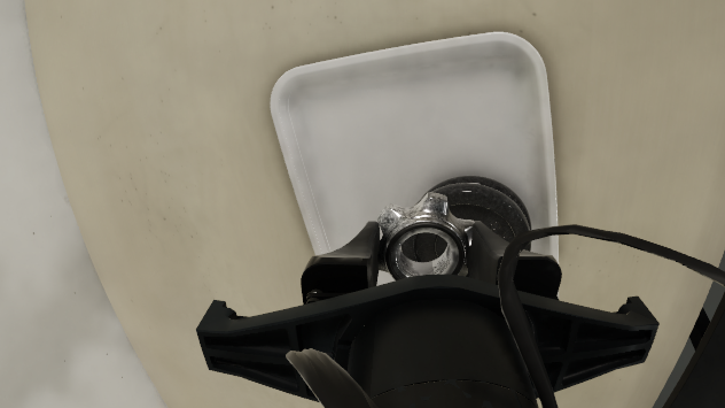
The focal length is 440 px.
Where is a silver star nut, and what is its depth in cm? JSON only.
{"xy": [403, 222], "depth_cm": 20.0}
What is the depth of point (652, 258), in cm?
31.6
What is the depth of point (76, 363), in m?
0.408
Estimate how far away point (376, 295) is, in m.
0.127
